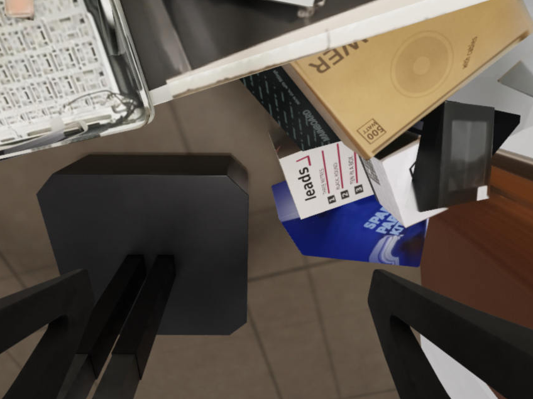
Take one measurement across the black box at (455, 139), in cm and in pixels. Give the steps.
True span ≈ 18.4 cm
Endpoints: (447, 206), (460, 102)
Span in the image = √((460 − 447)² + (206 − 102)²) = 105 px
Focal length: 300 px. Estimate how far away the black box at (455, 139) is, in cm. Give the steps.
Depth = focal length × true span / span in the image = 300 × 18.4 / 105 = 52.6 cm
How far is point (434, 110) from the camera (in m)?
0.504
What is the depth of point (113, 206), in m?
0.853
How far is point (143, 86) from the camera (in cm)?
24.3
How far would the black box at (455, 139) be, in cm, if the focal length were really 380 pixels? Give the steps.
Depth = focal length × true span / span in the image = 380 × 18.4 / 105 = 66.6 cm
